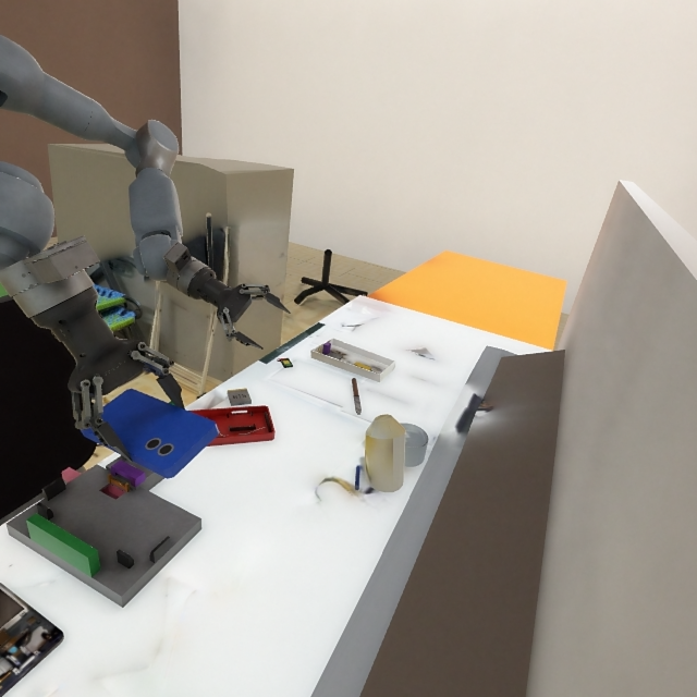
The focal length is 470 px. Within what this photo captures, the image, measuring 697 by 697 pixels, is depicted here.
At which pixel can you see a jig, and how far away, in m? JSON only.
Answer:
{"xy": [133, 545], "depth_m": 0.571}

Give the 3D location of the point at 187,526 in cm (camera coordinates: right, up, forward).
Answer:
(-20.5, -22.7, 60.5)

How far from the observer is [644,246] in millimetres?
509

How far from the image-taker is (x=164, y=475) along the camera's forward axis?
53.8 cm

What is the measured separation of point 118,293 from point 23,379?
133.3 cm

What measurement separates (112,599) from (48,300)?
0.333 m

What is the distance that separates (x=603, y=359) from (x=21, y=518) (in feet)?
2.352

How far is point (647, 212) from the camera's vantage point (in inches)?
22.99

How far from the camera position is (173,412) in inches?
24.04

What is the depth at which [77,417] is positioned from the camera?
1.741ft

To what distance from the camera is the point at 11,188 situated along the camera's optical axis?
18.06 inches

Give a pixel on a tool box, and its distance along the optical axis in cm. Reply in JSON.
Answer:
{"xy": [378, 362], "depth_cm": 110.8}

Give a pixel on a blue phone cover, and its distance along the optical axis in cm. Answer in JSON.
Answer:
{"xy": [163, 450], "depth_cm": 55.6}

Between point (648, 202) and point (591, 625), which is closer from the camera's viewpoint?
point (591, 625)

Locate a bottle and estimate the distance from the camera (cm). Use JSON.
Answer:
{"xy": [386, 444], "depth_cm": 71.6}

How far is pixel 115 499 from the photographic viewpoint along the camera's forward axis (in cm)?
64.7

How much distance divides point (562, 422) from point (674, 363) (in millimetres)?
439

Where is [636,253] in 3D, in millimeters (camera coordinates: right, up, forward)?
(330, 109, 543)

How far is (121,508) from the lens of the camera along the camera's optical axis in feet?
2.025

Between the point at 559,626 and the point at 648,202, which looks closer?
the point at 559,626

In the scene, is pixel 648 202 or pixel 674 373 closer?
pixel 674 373
